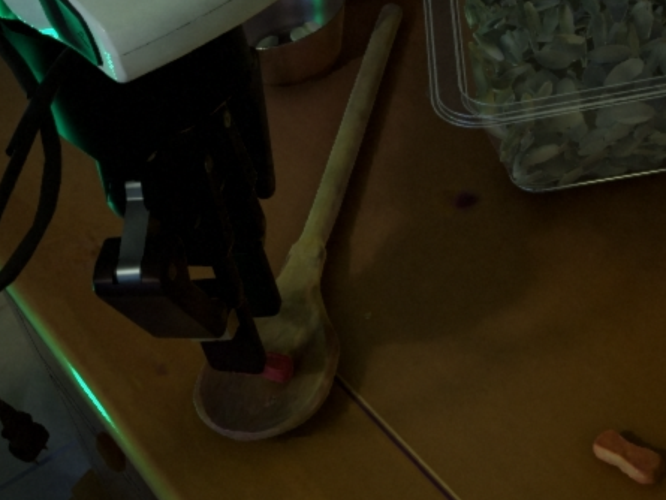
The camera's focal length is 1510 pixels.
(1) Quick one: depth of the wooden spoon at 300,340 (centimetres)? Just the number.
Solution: 63.6
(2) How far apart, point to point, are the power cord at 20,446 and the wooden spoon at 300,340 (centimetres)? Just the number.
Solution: 45.3
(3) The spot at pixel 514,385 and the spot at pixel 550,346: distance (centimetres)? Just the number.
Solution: 2.4
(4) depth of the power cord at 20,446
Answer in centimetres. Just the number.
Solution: 103.0
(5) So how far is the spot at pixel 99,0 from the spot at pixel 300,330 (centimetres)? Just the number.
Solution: 24.8
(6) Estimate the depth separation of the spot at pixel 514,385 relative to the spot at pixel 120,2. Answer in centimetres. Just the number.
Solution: 18.7
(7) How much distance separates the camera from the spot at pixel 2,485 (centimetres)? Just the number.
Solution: 185.0
